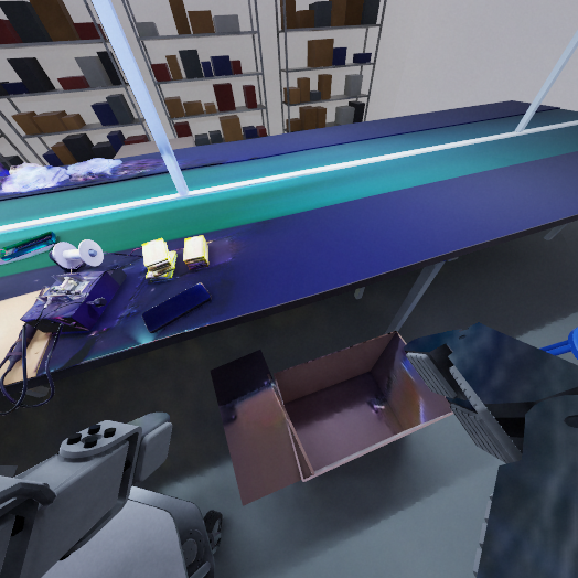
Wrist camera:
1. The carton @ <264, 420> and the spot at <282, 455>: distance?
approx. 0.104 m
2. What's the camera's distance to the phone @ <156, 320>?
approx. 0.532 m
3. Depth check: is the soldering machine @ <72, 291> in front of the carton @ <264, 420> from the camera's point of view? (yes/no)
yes
4. The spot at <254, 490> vs the soldering iron @ <20, 351>: is the first one nearer the camera? (yes/no)
no
5. how far between the soldering machine @ <72, 291> and the soldering iron @ <20, 351>
approx. 0.164 m
6. I'm trying to tell which is farther from the camera, the spot at <154, 258> or the spot at <377, 411>.
the spot at <377, 411>
7. Taking depth into account, what's the distance between the spot at <254, 490> and the phone @ <156, 320>?
approx. 0.534 m
8. Is the spot at <282, 455> in front of the spot at <109, 204>, as seen from the camera? (yes/no)
yes
